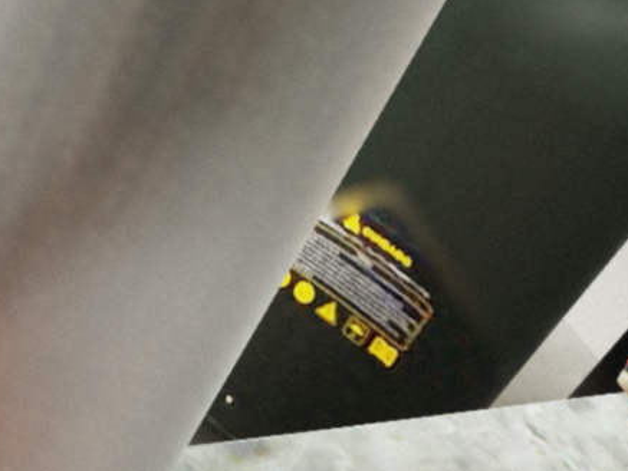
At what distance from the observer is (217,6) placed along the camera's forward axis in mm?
139

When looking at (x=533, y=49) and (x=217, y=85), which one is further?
(x=533, y=49)

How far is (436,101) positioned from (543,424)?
70.0 cm

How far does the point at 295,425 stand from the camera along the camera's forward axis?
1.240m

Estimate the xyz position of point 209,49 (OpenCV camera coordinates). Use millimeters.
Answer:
(-13, -23, 142)

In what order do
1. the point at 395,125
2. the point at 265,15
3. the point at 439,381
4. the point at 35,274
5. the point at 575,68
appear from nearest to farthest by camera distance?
the point at 265,15 → the point at 35,274 → the point at 575,68 → the point at 395,125 → the point at 439,381

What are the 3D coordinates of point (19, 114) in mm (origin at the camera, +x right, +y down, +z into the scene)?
(-39, -16, 153)

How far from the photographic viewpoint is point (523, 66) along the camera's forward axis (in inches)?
39.70

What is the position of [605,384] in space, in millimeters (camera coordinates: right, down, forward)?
(399, 203, 1519)

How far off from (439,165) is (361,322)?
0.194m

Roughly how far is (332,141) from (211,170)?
0.059ft

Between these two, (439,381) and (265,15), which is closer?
(265,15)

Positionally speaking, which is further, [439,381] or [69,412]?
[439,381]

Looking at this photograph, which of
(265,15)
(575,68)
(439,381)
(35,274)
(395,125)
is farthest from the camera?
(439,381)

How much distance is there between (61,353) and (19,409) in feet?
0.043

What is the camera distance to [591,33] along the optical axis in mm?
993

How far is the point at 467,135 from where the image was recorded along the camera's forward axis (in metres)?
1.051

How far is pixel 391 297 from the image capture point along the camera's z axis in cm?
114.1

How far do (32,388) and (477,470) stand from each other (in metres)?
0.205

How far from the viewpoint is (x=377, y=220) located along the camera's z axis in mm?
1119

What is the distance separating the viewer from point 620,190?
1075mm

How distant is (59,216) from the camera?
0.156 meters
